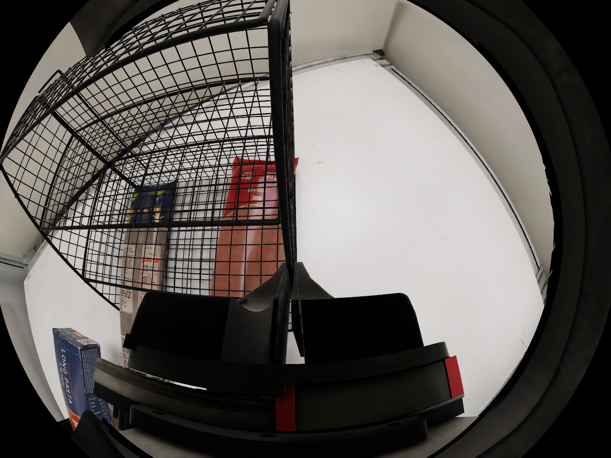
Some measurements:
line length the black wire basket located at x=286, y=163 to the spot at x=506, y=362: 457 mm.
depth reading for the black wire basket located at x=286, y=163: 85 mm.
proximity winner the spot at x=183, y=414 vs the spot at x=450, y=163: The spot at x=183, y=414.
